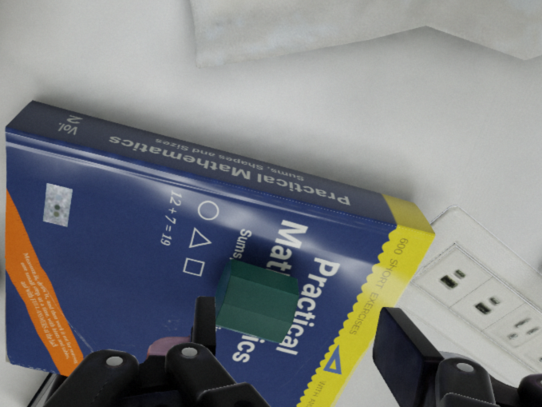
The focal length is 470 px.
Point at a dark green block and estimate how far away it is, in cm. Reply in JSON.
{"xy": [251, 290], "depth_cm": 25.0}
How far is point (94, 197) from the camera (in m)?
0.260
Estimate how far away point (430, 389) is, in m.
0.128
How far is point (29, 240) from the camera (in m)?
0.279
